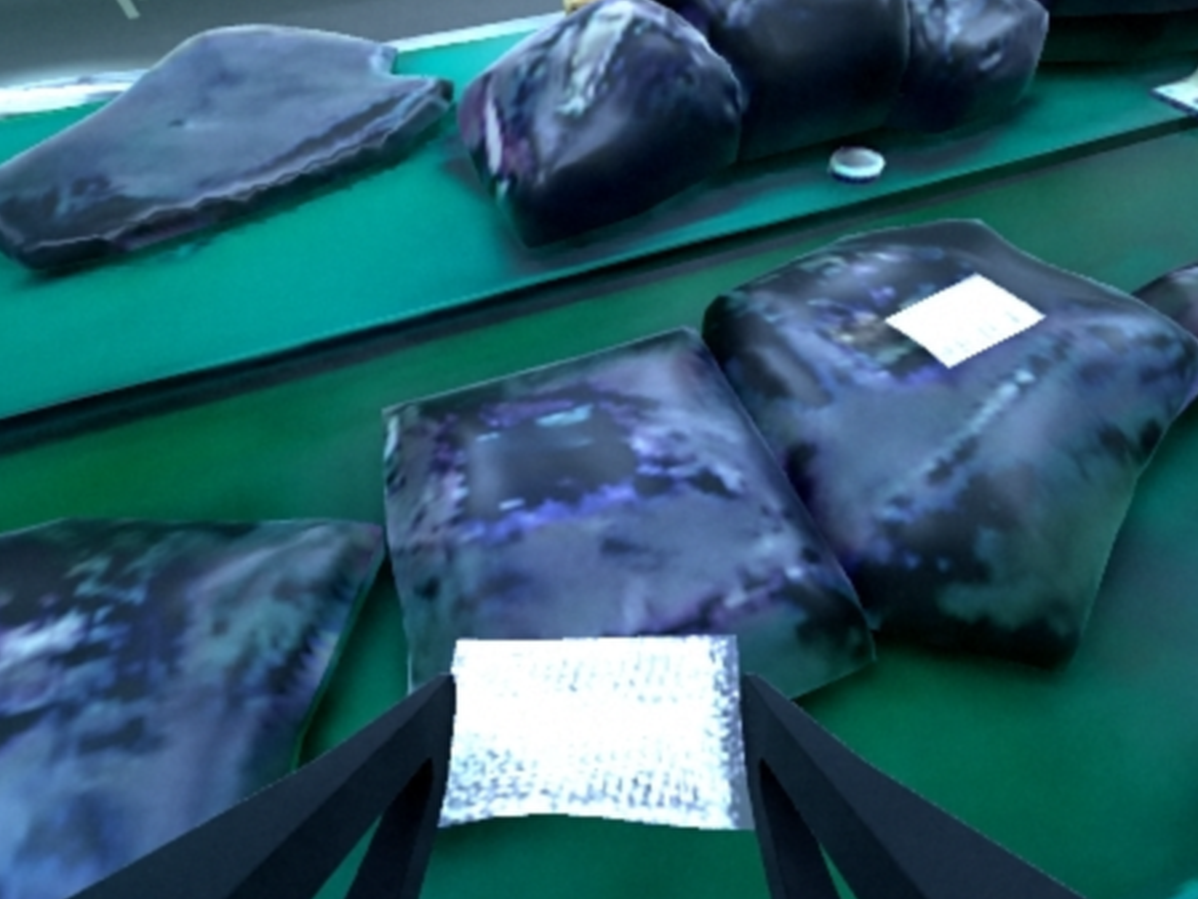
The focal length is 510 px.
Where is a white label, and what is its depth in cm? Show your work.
Position in the image: (569, 729)
Edges: (454, 732), (741, 732)
Apparent size = 741 - 454 = 287 px
True size ≈ 5.6 cm
Depth = focal length · true size / apparent size = 510 · 5.6 / 287 = 10.0 cm
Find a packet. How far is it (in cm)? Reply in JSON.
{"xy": [876, 454], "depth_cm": 18.8}
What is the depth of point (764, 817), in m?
0.09
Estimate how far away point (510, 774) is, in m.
0.10
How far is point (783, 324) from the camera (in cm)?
22.6
